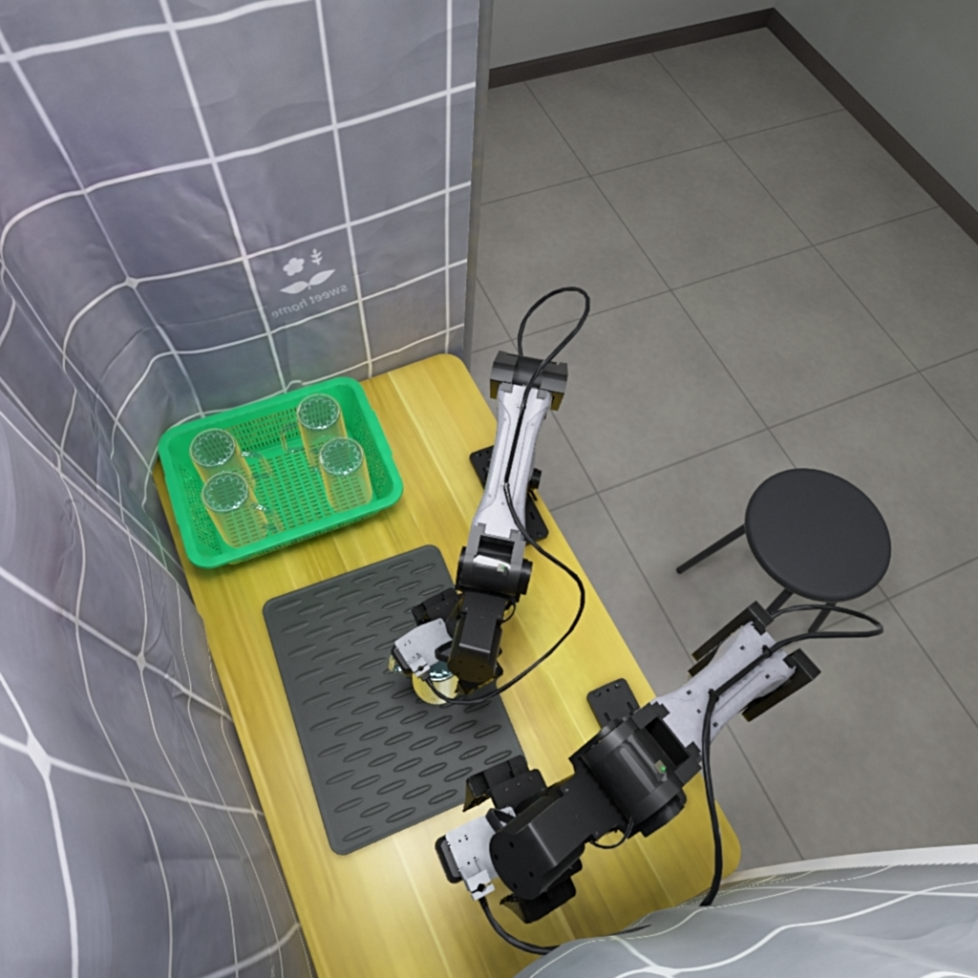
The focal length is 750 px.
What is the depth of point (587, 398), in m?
2.341
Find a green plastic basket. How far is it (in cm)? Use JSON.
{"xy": [173, 458], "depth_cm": 122.1}
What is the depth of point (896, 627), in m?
2.047
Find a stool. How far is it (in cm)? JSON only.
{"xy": [794, 520], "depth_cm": 165.7}
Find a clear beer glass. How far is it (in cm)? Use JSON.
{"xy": [202, 452], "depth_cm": 117.6}
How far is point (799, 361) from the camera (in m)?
2.462
